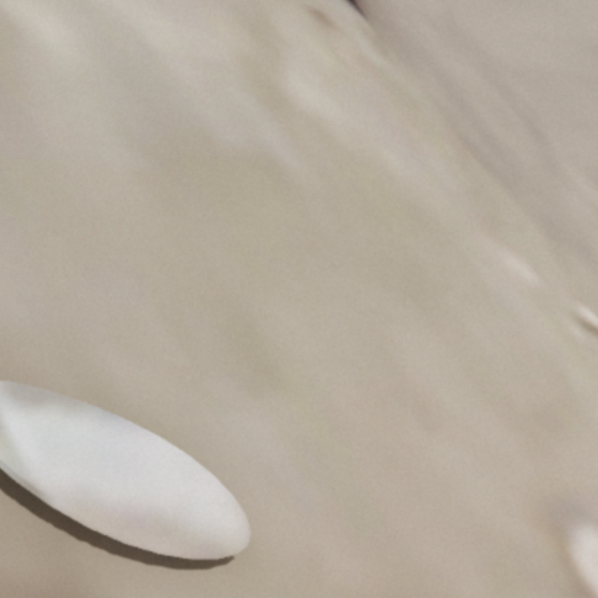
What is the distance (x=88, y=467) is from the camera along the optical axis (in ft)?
0.56

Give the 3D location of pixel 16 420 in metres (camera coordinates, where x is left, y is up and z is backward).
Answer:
(0.032, -0.014, -0.167)

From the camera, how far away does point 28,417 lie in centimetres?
16.9

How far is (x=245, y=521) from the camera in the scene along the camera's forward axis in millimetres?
186

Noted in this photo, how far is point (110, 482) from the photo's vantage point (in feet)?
0.56

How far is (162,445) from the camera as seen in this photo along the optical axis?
18.4cm

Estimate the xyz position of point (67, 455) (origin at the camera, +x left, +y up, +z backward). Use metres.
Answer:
(0.026, -0.018, -0.169)

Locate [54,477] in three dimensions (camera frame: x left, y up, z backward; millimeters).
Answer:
(27, -20, -165)

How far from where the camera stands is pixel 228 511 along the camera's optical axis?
0.18 m

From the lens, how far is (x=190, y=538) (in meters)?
0.17

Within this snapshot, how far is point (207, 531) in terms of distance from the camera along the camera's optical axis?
17.9 cm

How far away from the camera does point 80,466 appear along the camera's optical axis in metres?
0.17
